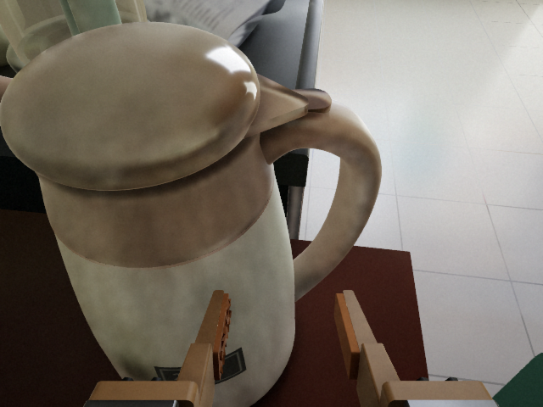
Operator: Compared with the jaws, is point (376, 181) on the left or the right?
Robot: right
Operator: Tell me the distance from the viewpoint to point (253, 61).
Robot: 46.2cm
Operator: Is point (253, 61) leftward or rightward of the gripper?
Robot: left
Operator: To grab point (136, 305), do I steer left or right?
Robot: left
Operator: What's the along-axis gap between the gripper tips and point (136, 305)?
Robot: 1.3cm
Operator: How far is point (376, 181) in front of your fingers, counting only the gripper's forward direction?
Robot: 6.8cm
